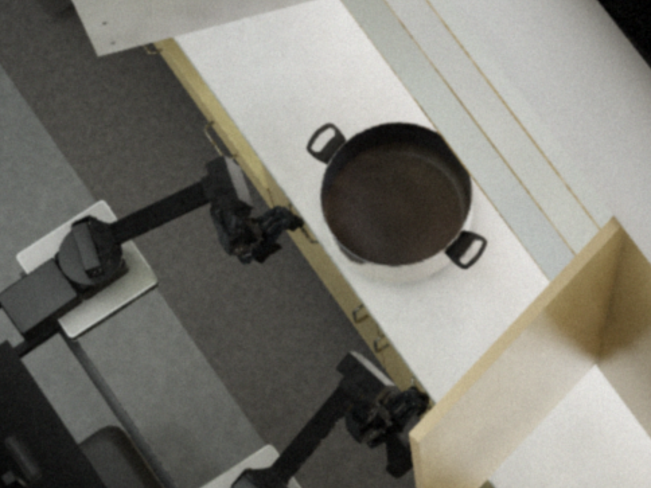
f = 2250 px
The pot seen at x=410, y=188 appears at a camera distance of 14.9 ft.
The spot at pixel x=250, y=227 has a depth from the camera of 14.8 ft.
The cabinet door seen at x=557, y=360 is at a depth of 12.1 ft.
Measured from the camera, the spot at pixel x=467, y=418 is 11.0 ft away.
Relative to the camera, the spot at pixel x=416, y=476 sits at a depth of 11.4 ft.
